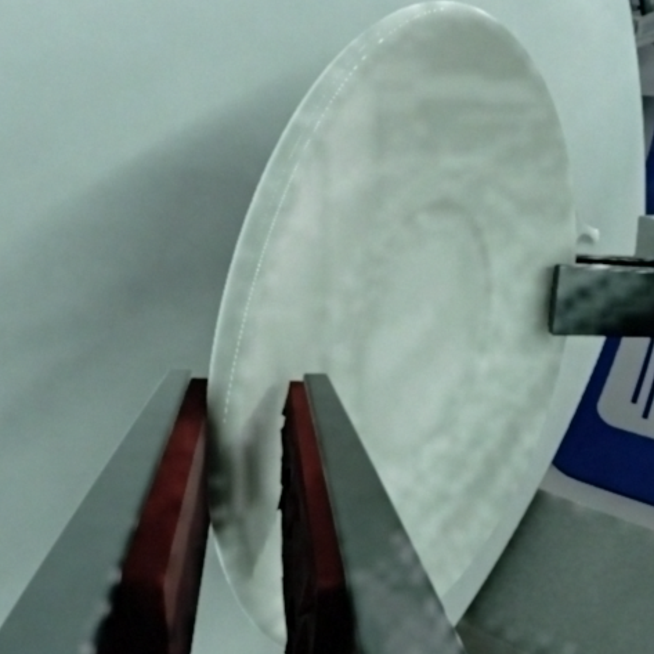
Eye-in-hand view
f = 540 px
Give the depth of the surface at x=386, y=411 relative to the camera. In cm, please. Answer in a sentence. The surface at x=386, y=411 sits about 12.0 cm away.
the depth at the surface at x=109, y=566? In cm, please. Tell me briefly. 3.2 cm from the camera.
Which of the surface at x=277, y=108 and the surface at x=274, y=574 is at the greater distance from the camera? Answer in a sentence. It would be the surface at x=277, y=108.
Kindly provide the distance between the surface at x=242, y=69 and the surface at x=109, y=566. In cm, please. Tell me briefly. Close to 11.3 cm.
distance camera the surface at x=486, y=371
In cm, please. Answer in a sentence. The camera is 15.6 cm from the surface at x=486, y=371.
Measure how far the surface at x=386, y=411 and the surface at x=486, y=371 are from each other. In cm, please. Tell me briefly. Straight line: 5.0 cm.
